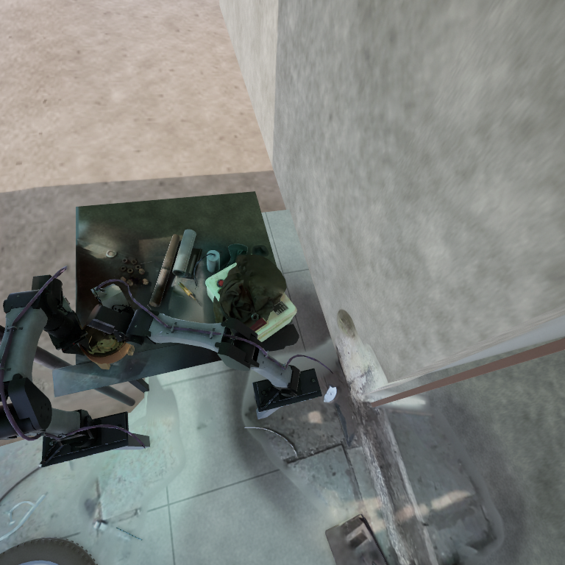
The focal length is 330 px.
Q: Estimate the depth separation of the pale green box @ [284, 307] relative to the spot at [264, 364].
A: 290 mm
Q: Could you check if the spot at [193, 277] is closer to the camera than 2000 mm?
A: yes
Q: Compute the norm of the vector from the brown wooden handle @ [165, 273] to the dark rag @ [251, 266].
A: 325 mm
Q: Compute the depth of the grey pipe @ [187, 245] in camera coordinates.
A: 1263 mm
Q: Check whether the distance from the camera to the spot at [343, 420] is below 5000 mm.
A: yes
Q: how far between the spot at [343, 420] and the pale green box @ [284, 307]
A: 1089 mm
